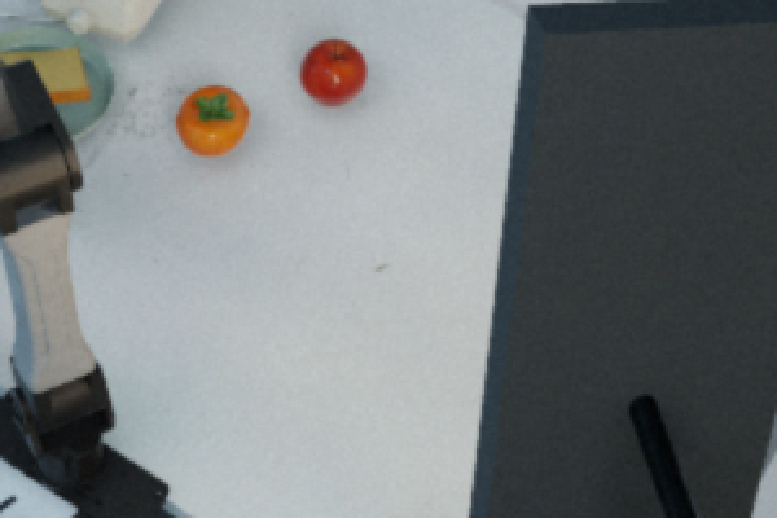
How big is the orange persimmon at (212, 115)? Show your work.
True span ≈ 8.5 cm
Edge pixels: (212, 86), (212, 157)
Apparent span = 157 - 86 = 71 px
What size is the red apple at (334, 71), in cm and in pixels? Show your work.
True span ≈ 8.1 cm
Edge pixels: (334, 39), (334, 108)
Apparent span = 108 - 39 = 69 px
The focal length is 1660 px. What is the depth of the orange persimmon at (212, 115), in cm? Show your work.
Depth = focal length · true span / apparent span = 1660 · 8.5 / 71 = 198.7 cm
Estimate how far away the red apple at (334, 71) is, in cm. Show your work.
Depth = focal length · true span / apparent span = 1660 · 8.1 / 69 = 194.9 cm
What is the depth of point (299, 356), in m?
1.745
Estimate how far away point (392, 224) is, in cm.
187.2
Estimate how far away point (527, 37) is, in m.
0.876
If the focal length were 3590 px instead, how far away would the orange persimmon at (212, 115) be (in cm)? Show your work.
Depth = focal length · true span / apparent span = 3590 · 8.5 / 71 = 429.8 cm
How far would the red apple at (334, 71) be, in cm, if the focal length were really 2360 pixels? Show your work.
Depth = focal length · true span / apparent span = 2360 · 8.1 / 69 = 277.0 cm
